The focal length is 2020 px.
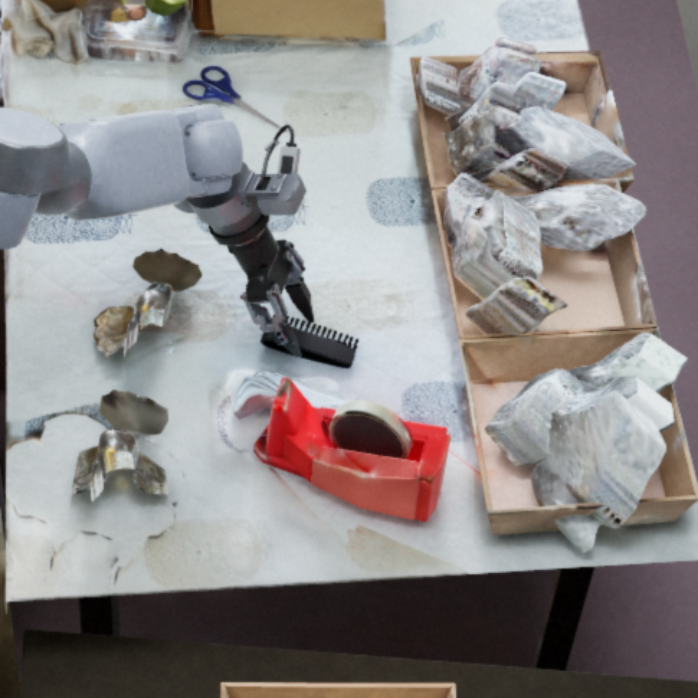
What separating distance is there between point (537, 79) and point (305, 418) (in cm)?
57.0

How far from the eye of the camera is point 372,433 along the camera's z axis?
2195 millimetres

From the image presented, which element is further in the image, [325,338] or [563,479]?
[325,338]

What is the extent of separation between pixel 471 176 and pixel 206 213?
0.446m

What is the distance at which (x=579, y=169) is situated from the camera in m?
2.498

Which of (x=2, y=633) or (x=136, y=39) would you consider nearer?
(x=2, y=633)

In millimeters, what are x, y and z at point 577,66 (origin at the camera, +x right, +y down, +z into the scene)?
(302, -372, 2664)

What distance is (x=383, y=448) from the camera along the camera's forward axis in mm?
2205

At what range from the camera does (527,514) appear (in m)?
2.180

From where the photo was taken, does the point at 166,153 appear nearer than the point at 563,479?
Yes

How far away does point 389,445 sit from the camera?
2197 mm

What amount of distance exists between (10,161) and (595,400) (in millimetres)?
706

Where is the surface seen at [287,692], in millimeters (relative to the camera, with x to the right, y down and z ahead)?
(-61, 340, 2005)

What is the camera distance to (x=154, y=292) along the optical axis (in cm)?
233.6

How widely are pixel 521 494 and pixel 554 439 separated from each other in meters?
0.078

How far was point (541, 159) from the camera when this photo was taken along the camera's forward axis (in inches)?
96.89

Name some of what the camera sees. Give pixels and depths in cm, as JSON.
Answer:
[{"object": "red tape dispenser", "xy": [301, 445], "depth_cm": 222.2}, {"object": "black cleaning brush", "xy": [338, 357], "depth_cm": 235.7}]

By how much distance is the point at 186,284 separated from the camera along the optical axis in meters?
2.401
